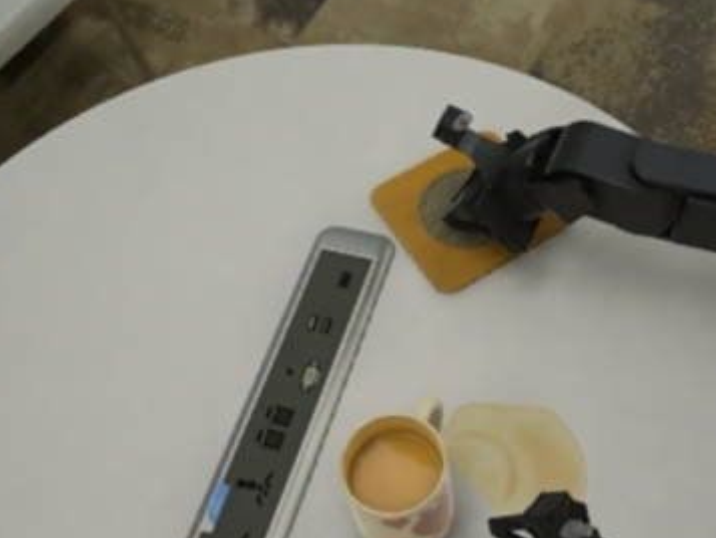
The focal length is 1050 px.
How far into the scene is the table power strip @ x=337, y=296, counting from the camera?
Somewhere near 100.5 cm.
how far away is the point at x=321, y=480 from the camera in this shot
Close to 91.2 cm.
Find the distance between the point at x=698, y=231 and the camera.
85.4 cm, roughly.
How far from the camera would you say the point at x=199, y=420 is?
Estimated at 95.9 cm.
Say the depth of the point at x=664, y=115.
199.6 cm from the camera.
